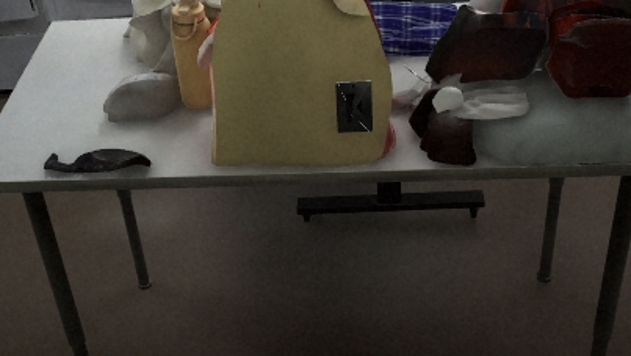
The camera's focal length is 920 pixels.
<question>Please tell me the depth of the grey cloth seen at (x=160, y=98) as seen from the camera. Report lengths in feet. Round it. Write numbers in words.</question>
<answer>Seven feet</answer>
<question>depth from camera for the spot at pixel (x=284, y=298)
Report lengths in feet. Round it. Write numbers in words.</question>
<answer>Ten feet</answer>
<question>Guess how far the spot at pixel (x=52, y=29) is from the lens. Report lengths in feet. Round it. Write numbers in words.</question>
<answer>Eight feet</answer>
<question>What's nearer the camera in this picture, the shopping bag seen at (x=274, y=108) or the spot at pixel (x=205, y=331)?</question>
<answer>The shopping bag seen at (x=274, y=108)</answer>
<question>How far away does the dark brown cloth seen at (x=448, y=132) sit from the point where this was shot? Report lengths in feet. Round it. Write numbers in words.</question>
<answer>Six feet</answer>
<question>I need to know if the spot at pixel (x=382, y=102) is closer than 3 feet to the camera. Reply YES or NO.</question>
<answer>NO</answer>
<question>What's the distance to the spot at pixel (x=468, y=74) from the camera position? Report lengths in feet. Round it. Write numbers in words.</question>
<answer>Six feet</answer>
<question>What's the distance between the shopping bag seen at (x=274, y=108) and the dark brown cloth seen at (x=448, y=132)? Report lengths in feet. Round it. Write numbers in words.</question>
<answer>One foot</answer>
